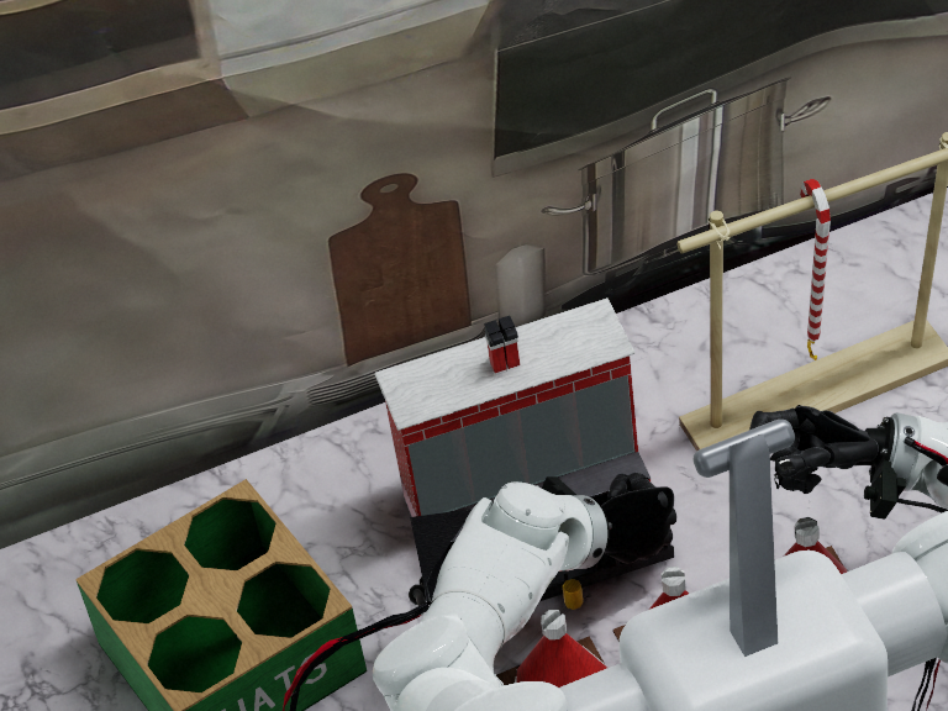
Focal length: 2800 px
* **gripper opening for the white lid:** 9 cm
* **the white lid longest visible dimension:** 28 cm
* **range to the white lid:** 312 cm
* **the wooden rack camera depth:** 331 cm
